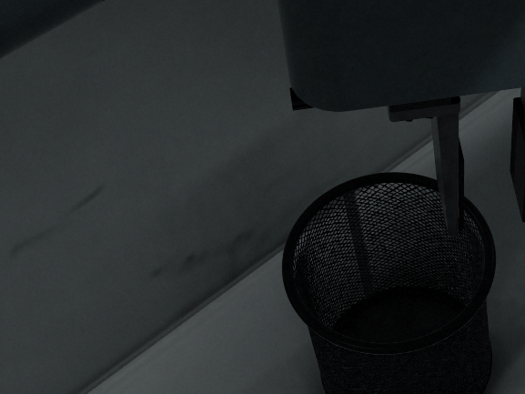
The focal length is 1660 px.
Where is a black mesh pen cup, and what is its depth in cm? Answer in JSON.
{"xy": [416, 330], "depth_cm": 82.3}
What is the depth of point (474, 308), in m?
0.717
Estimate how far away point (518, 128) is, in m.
0.683
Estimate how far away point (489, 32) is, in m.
0.590
